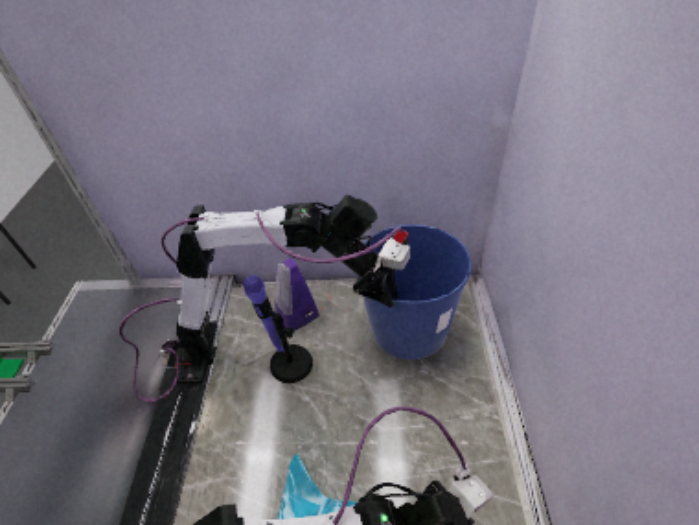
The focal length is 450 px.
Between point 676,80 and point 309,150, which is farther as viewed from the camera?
point 309,150

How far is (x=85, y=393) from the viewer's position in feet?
3.625

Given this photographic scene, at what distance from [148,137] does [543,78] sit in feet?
2.815

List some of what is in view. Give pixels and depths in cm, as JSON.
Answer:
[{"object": "purple box", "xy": [306, 304], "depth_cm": 119.8}, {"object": "black stand", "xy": [298, 363], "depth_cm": 111.9}]

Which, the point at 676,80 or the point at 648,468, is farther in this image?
the point at 648,468

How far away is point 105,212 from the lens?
121.5cm

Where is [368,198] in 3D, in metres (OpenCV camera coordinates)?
(0.047, -0.167, 1.191)

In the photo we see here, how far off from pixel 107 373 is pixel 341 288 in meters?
0.699

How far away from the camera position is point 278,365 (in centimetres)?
111.9

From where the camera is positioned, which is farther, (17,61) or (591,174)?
(17,61)

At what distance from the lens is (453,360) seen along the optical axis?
44.28 inches

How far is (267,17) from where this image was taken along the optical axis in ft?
2.911

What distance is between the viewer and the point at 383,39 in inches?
36.40

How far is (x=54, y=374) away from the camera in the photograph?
3.786 feet

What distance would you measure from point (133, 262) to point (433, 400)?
988mm

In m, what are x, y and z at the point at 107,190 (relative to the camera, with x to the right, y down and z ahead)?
(-0.658, -0.195, 1.162)

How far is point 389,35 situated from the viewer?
0.920 metres

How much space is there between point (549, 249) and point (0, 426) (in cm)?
134.9
